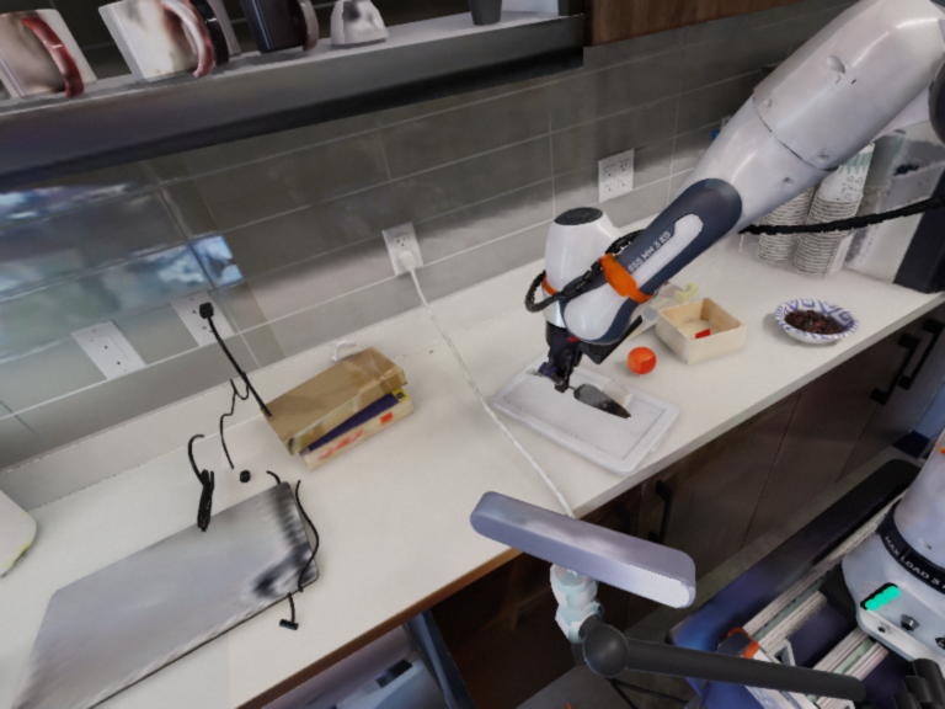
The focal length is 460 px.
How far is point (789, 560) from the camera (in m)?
0.735
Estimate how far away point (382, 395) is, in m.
0.984
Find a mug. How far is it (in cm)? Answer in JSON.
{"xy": [59, 62], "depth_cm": 45.7}
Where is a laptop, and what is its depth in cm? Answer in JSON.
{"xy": [128, 628], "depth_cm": 70.6}
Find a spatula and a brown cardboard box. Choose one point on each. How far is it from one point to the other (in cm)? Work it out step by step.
Spatula: at (590, 390), depth ≈ 84.9 cm
Brown cardboard box: at (310, 399), depth ≈ 95.7 cm
Difference across the image ≈ 55.7 cm
Depth difference = 95.7 - 84.9 = 10.8 cm
Straight-line distance = √(difference across the image² + depth difference²) = √(55.7² + 10.8²) = 56.7 cm
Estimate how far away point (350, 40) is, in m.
0.637
